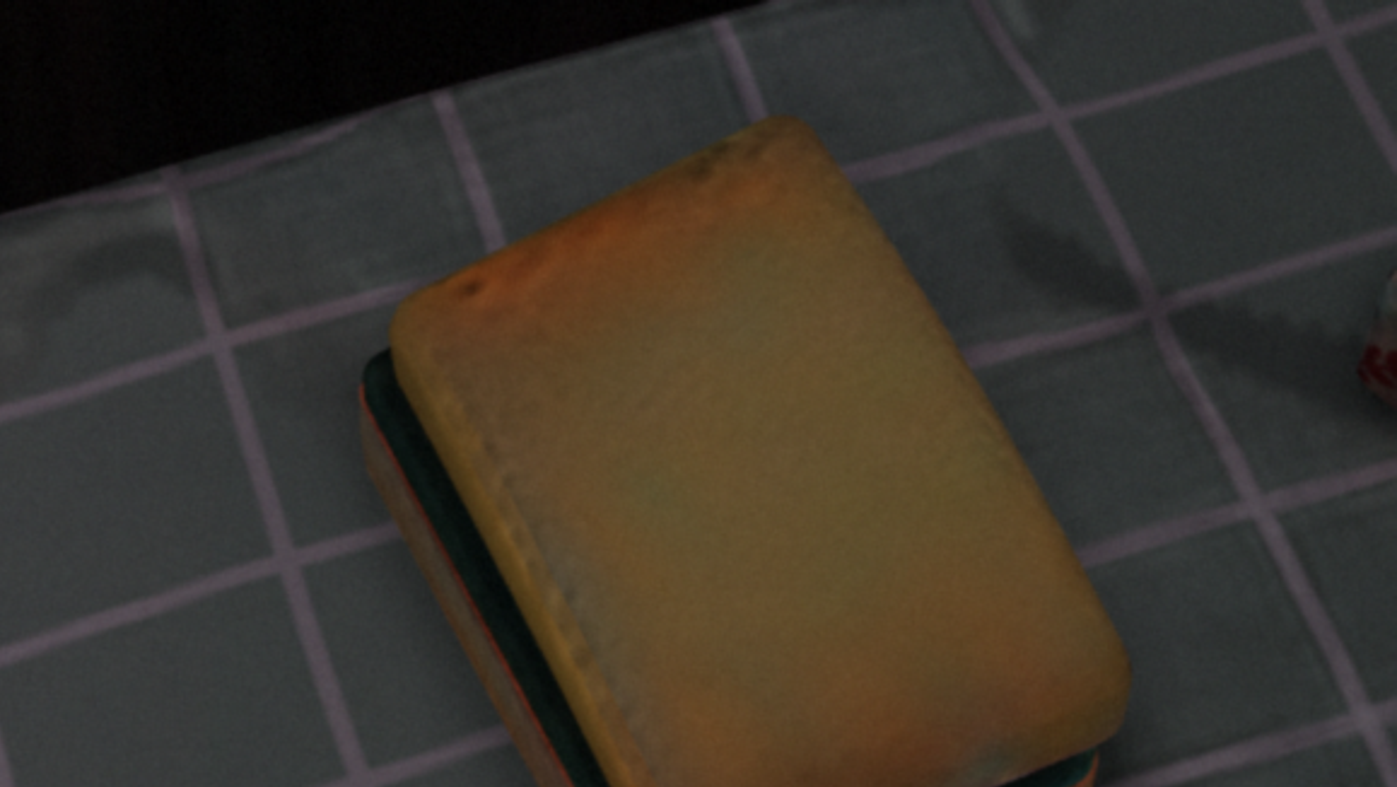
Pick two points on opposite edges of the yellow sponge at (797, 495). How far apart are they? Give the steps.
Physical span ≈ 6.9 cm
Opposite edges: (533, 633), (986, 398)
Span in pixels = √((986 − 533)² + (633 − 398)²) = 510 px
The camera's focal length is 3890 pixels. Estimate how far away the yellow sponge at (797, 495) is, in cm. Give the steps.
Distance from the camera = focal length × physical span / span in pixels = 3890 × 6.9 / 510 = 52.6 cm
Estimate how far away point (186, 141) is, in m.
0.848
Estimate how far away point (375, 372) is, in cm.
55.8
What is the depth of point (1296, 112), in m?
0.618
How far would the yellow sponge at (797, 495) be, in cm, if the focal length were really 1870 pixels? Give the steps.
Distance from the camera = focal length × physical span / span in pixels = 1870 × 6.9 / 510 = 25.3 cm
